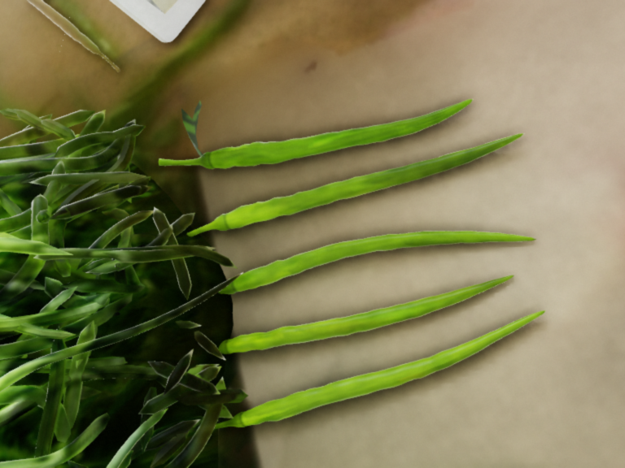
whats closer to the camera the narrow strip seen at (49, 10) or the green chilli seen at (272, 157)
The green chilli
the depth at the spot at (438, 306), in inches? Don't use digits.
Seventeen inches
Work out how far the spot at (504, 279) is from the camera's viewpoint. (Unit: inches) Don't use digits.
Seventeen inches
